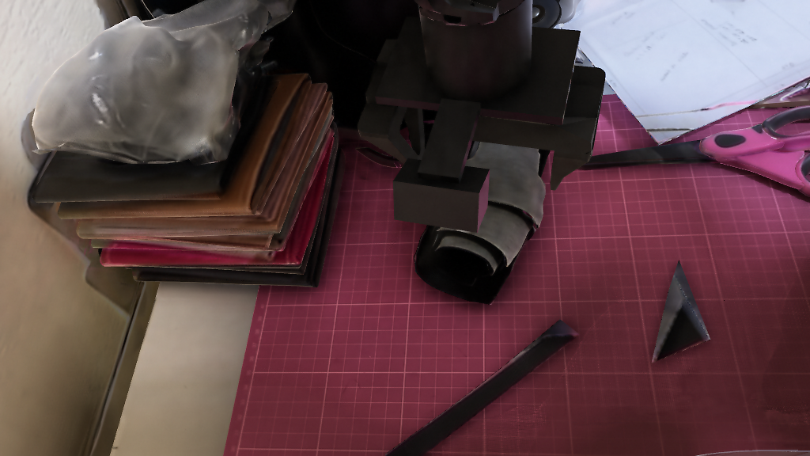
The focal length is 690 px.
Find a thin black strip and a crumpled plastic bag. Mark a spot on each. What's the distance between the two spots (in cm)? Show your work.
Thin black strip: pixel (504, 378), depth ≈ 42.3 cm
Crumpled plastic bag: pixel (138, 66), depth ≈ 39.3 cm
Difference across the image ≈ 28.2 cm
Depth difference = 42.3 − 39.3 = 3.0 cm
Distance = √(difference across the image² + depth difference²) = √(28.2² + 3.0²) = 28.4 cm
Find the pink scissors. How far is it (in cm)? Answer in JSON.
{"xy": [744, 153], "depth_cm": 48.6}
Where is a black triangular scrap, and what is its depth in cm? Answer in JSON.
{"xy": [682, 331], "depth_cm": 42.5}
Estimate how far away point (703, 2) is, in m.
0.57
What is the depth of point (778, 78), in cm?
50.7
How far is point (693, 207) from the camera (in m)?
0.48
